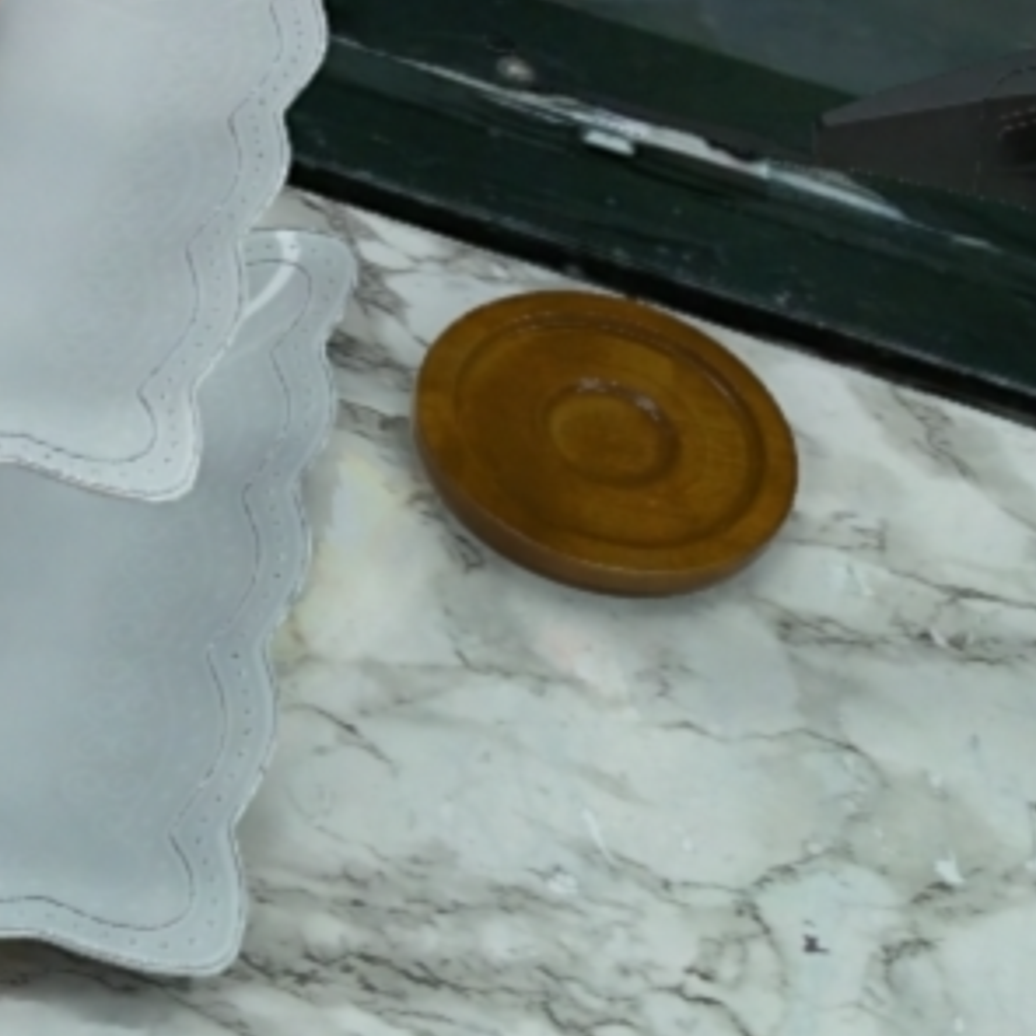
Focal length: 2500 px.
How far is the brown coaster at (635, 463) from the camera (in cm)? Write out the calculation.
True span ≈ 11.0 cm
Opposite edges: (419, 371), (787, 518)
Span in the image = √((787 - 419)² + (518 - 371)²) = 396 px
Distance = focal length × true span / span in the image = 2500 × 11.0 / 396 = 69.4 cm
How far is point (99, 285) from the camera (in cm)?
51.1
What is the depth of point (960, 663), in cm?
68.3
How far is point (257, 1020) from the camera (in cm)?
54.2
